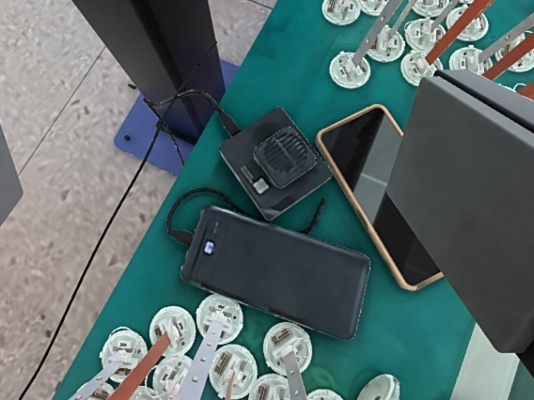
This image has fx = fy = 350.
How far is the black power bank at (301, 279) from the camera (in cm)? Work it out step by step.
Real size ≈ 15.6 cm
Opposite edges: (191, 241), (362, 300)
Apparent size = √((362 - 191)² + (300 - 241)²) = 181 px
Depth = focal length · real size / apparent size = 350 · 15.6 / 181 = 30.2 cm
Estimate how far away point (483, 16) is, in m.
0.379
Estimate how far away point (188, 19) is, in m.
0.621
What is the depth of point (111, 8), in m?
0.521
